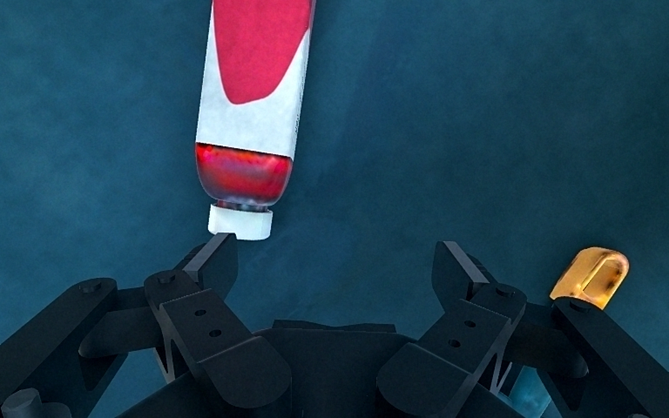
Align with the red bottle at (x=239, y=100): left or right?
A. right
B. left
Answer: B. left
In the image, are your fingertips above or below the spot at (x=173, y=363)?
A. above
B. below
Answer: A. above
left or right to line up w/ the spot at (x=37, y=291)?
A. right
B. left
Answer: B. left
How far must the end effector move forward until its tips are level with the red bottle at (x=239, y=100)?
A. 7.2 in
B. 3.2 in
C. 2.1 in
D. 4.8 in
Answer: C. 2.1 in
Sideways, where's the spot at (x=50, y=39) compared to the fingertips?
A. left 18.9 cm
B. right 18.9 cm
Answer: A. left 18.9 cm
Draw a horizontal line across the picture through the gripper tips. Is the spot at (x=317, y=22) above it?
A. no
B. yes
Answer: B. yes
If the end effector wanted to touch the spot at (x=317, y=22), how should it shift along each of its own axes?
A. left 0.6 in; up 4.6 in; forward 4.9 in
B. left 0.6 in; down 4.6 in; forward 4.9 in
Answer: A. left 0.6 in; up 4.6 in; forward 4.9 in
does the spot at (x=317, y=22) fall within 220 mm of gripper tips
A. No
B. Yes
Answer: B. Yes
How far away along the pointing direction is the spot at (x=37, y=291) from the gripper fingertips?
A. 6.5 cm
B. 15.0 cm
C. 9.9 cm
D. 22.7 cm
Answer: A. 6.5 cm
